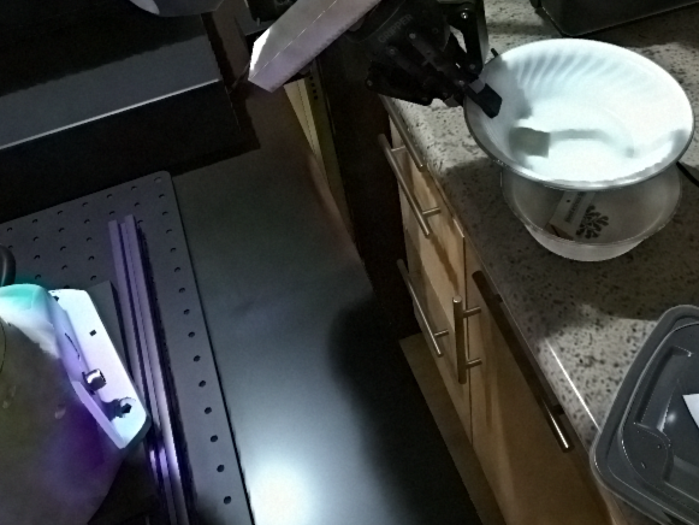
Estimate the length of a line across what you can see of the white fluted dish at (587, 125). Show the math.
Actual span ≈ 18.1 cm
Opposite edges: (464, 114), (693, 114)
Span in pixels = 693 - 464 = 229 px
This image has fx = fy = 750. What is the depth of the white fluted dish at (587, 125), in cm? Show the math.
Distance = focal length * actual span / span in pixels = 750 * 18.1 / 229 = 59.3 cm
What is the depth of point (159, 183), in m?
0.77
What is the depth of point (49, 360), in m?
0.49
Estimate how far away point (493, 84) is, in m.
0.64
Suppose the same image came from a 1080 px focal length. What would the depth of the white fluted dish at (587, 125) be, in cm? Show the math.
Distance = focal length * actual span / span in pixels = 1080 * 18.1 / 229 = 85.4 cm
